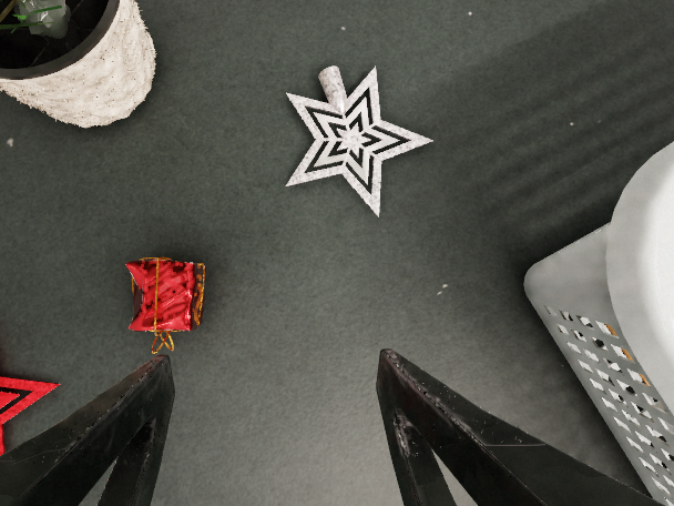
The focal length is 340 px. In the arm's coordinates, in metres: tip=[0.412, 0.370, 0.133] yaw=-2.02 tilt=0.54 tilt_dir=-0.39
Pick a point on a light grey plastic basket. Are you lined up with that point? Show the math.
Light grey plastic basket: at (635, 272)
Where the gripper would land: (283, 328)
Gap right in the picture ~ 0.103 m
Gap up in the picture ~ 0.025 m
Picture right, in the arm's axes = (cos(yaw), sin(yaw)) = (cos(-2.02), sin(-2.02)) = (-0.434, -0.901)
Picture up, in the arm's axes = (-sin(yaw), cos(yaw)) = (0.901, -0.434)
Move = gap right * picture right + gap up * picture up = 0.103 * (-0.434, -0.901) + 0.025 * (0.901, -0.434) = (-0.022, -0.104) m
New position = tip + move = (0.412, 0.370) + (-0.022, -0.104) = (0.390, 0.266) m
Length of the move = sqrt((-0.022)**2 + (-0.104)**2) = 0.106 m
Lined up (within 0.02 m)? 0.106 >= 0.02, so no
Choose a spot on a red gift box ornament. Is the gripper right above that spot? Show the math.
Red gift box ornament: at (160, 279)
Where the gripper would land: (283, 328)
Gap right in the picture ~ -0.059 m
Gap up in the picture ~ 0.028 m
Picture right, in the arm's axes = (cos(yaw), sin(yaw)) = (cos(-2.02), sin(-2.02)) = (-0.434, -0.901)
Picture up, in the arm's axes = (-sin(yaw), cos(yaw)) = (0.901, -0.434)
Move = gap right * picture right + gap up * picture up = -0.059 * (-0.434, -0.901) + 0.028 * (0.901, -0.434) = (0.051, 0.041) m
New position = tip + move = (0.412, 0.370) + (0.051, 0.041) = (0.463, 0.411) m
Length of the move = sqrt(0.051**2 + 0.041**2) = 0.065 m
Lined up (within 0.02 m)? 0.065 >= 0.02, so no
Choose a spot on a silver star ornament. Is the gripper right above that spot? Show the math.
Silver star ornament: at (350, 142)
Where the gripper would land: (283, 328)
Gap right in the picture ~ 0.042 m
Gap up in the picture ~ 0.111 m
Picture right, in the arm's axes = (cos(yaw), sin(yaw)) = (cos(-2.02), sin(-2.02)) = (-0.434, -0.901)
Picture up, in the arm's axes = (-sin(yaw), cos(yaw)) = (0.901, -0.434)
Move = gap right * picture right + gap up * picture up = 0.042 * (-0.434, -0.901) + 0.111 * (0.901, -0.434) = (0.082, -0.086) m
New position = tip + move = (0.412, 0.370) + (0.082, -0.086) = (0.494, 0.284) m
Length of the move = sqrt(0.082**2 + (-0.086)**2) = 0.119 m
Lined up (within 0.02 m)? 0.119 >= 0.02, so no
